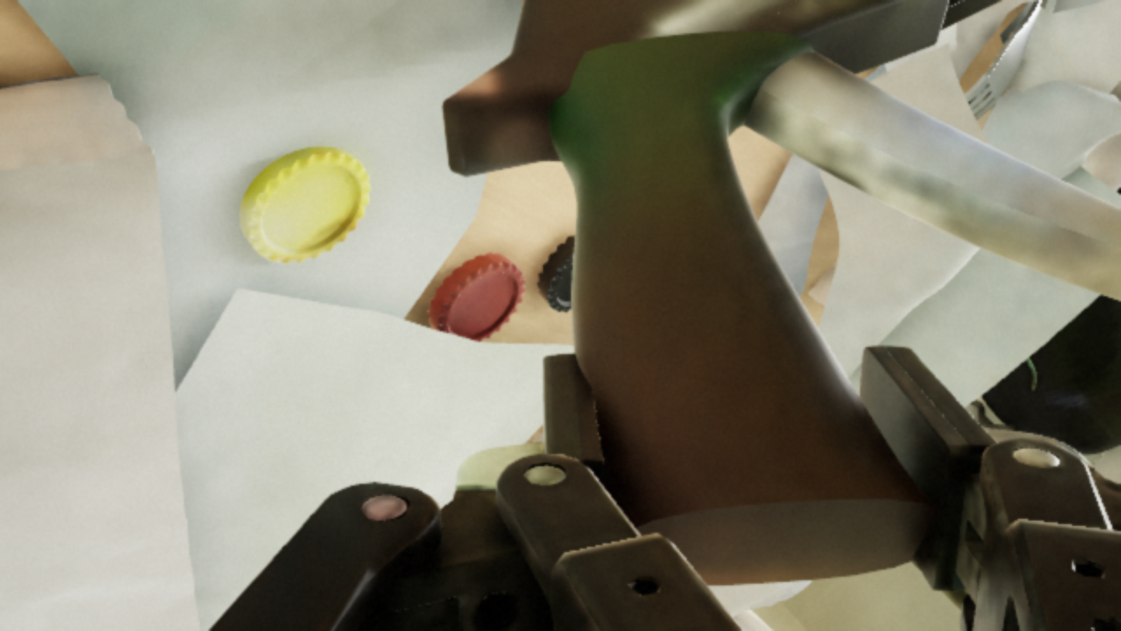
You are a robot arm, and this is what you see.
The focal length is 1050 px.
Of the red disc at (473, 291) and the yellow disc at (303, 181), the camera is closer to the yellow disc.
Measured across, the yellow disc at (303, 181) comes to three centimetres.
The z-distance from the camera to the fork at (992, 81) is forty-one centimetres.
